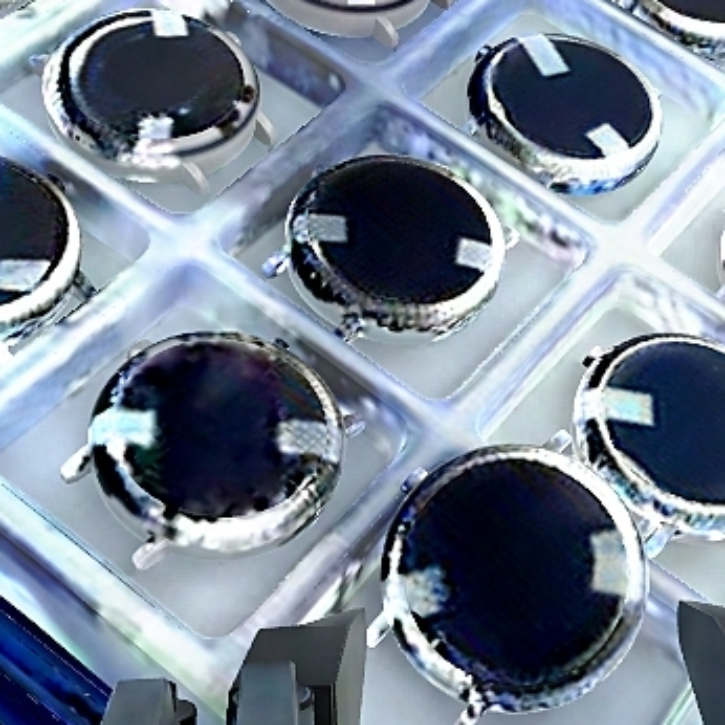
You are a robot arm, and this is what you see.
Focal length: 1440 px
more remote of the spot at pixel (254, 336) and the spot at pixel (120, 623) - The spot at pixel (254, 336)
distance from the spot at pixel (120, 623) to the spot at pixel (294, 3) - 16 centimeters
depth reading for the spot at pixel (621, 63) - 33 centimeters
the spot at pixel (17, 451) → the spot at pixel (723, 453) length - 13 centimeters
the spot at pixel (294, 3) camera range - 33 centimeters
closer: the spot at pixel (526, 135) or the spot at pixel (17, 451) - The spot at pixel (17, 451)
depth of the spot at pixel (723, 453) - 27 centimeters
